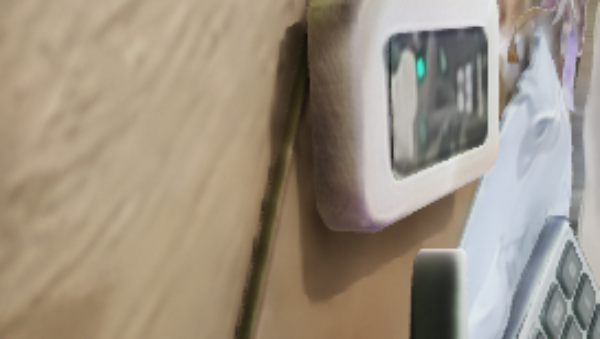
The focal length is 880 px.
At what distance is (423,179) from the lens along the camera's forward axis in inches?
9.40

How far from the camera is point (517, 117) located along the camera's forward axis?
335mm

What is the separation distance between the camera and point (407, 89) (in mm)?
227

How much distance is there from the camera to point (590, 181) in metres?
0.41

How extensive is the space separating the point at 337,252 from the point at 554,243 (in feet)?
0.48

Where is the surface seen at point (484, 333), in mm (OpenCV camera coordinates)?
(67, 60, 312)

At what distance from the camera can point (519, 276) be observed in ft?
1.11

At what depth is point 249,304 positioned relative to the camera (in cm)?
20.3

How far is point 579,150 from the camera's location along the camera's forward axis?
0.40m

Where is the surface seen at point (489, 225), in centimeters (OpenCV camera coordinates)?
(7.0, 2.1, 32.0)

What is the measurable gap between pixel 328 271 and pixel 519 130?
0.14 meters

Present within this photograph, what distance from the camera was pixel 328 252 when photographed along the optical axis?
228 mm
